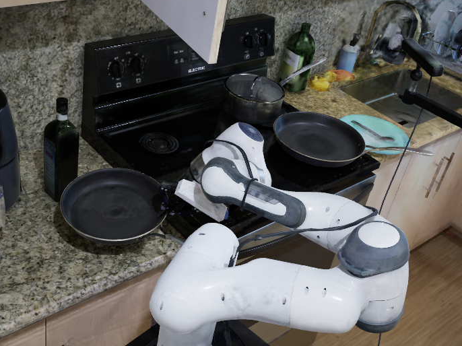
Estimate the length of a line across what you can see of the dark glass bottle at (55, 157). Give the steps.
Real size ≈ 9.3 cm
Edges: (43, 157), (78, 157)
Size in the image = 78 - 43 = 35 px
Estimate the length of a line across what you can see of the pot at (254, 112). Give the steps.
Real size ≈ 20.8 cm
Edges: (222, 98), (279, 113)
Size in the image = √((279 - 222)² + (113 - 98)²) = 59 px
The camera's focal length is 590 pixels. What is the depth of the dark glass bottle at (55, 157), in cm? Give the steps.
Distance = focal length · real size / size in the image = 590 · 9.3 / 35 = 156.8 cm
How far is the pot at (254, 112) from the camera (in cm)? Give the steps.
Distance = focal length · real size / size in the image = 590 · 20.8 / 59 = 208.0 cm
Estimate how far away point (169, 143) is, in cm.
193.7
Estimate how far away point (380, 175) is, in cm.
227.6
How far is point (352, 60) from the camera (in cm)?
265.4
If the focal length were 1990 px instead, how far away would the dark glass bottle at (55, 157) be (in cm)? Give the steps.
Distance = focal length · real size / size in the image = 1990 · 9.3 / 35 = 528.8 cm
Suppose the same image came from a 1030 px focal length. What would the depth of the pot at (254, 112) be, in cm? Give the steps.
Distance = focal length · real size / size in the image = 1030 · 20.8 / 59 = 363.1 cm
